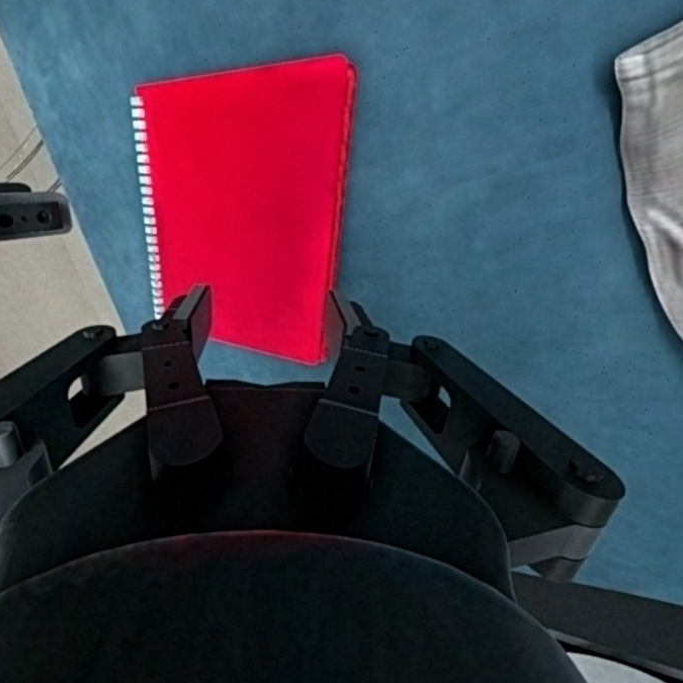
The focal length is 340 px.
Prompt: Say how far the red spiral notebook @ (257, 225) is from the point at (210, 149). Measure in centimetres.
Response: 6.5

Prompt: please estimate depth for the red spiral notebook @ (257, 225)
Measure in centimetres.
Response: 24.1

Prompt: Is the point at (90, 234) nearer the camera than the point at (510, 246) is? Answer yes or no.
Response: No

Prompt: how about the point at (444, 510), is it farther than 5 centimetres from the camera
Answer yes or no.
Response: Yes

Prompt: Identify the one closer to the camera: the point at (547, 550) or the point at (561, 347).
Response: point at (547, 550)

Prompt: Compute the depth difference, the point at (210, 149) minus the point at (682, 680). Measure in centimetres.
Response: -12.6

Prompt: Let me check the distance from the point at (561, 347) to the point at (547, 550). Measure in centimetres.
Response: 19.5

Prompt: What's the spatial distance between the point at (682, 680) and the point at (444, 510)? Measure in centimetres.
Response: 42.4

